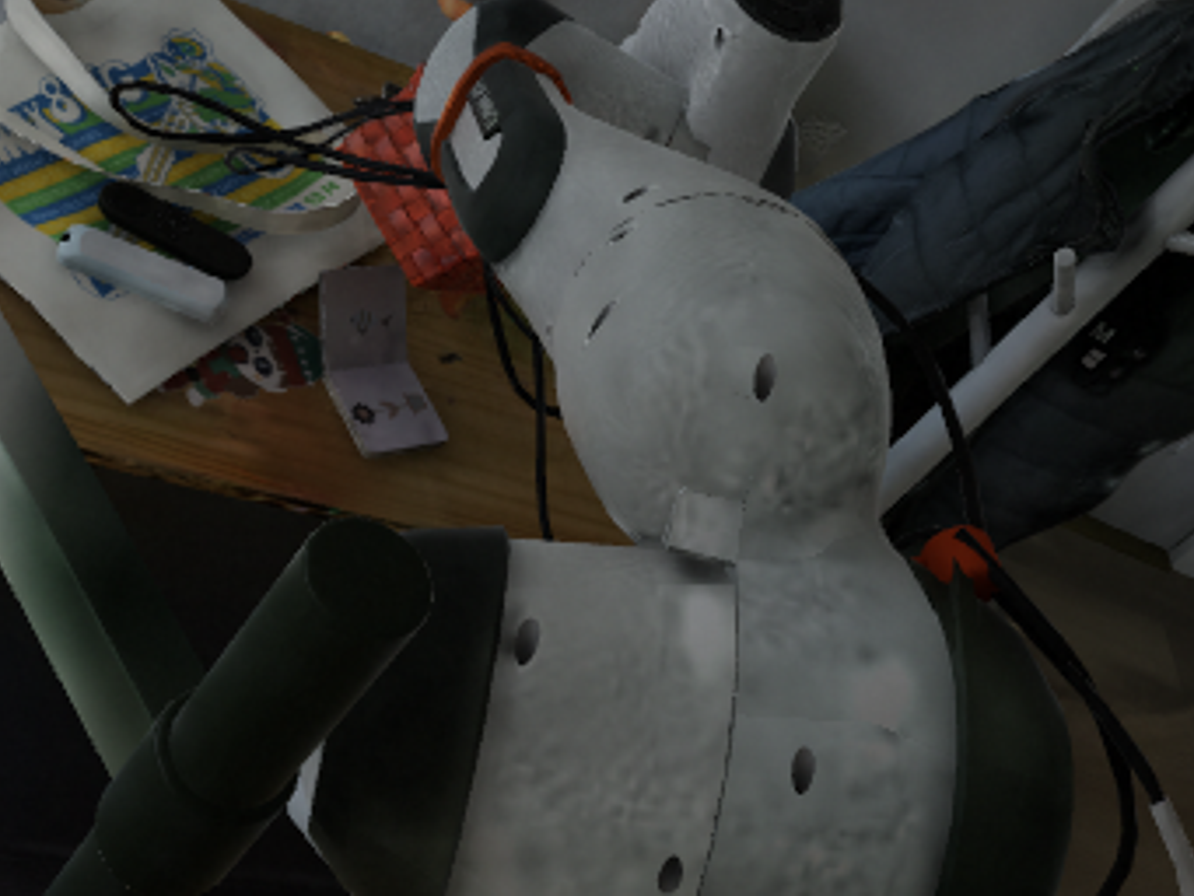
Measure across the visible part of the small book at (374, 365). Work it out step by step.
Physical span ≈ 13.6 cm
Edges: (347, 266), (398, 454)
Apparent span = sqrt((398 - 347)^2 + (454 - 266)^2) = 195 px
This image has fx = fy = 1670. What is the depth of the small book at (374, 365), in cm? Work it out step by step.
Depth = focal length * physical span / apparent span = 1670 * 13.6 / 195 = 116.5 cm
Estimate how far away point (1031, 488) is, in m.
1.511
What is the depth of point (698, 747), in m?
0.424
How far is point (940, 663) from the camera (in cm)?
45.7
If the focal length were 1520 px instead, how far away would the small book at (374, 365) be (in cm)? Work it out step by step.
Depth = focal length * physical span / apparent span = 1520 * 13.6 / 195 = 106.0 cm
